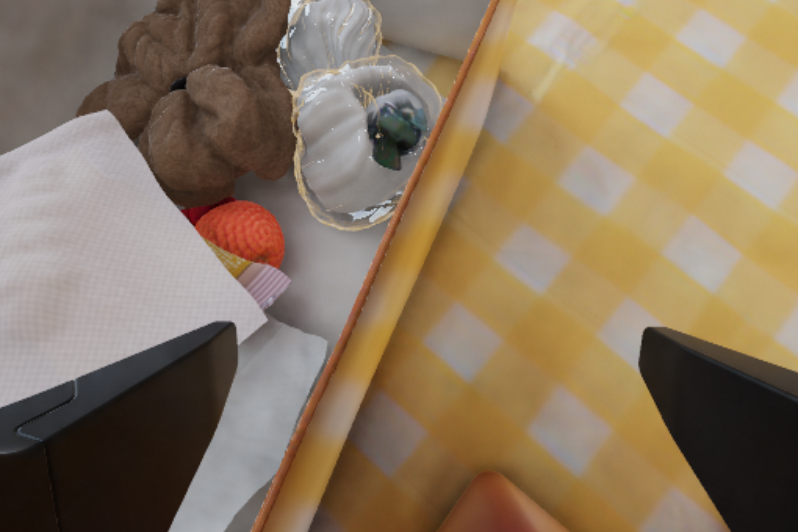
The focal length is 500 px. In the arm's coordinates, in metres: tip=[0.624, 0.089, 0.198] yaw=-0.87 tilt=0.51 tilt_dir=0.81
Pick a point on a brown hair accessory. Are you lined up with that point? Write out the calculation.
Brown hair accessory: pixel (240, 113)
Spot straight below the gripper: (431, 351)
Error right in the image ≈ -0.076 m
Error up in the image ≈ 0.090 m
Image right, in the arm's axes = (cos(yaw), sin(yaw)) = (cos(-0.87), sin(-0.87)) = (0.645, -0.764)
Image up, in the arm's axes = (-sin(yaw), cos(yaw)) = (0.764, 0.645)
Move = error right * image right + error up * image up = -0.076 * (0.645, -0.764) + 0.090 * (0.764, 0.645) = (0.020, 0.116) m
Target = tip + move = (0.624, 0.089) + (0.020, 0.116) = (0.644, 0.205) m
Length of the move = sqrt(0.020^2 + 0.116^2) = 0.118 m
Lined up (within 0.02 m)? 0.118 >= 0.02, so no
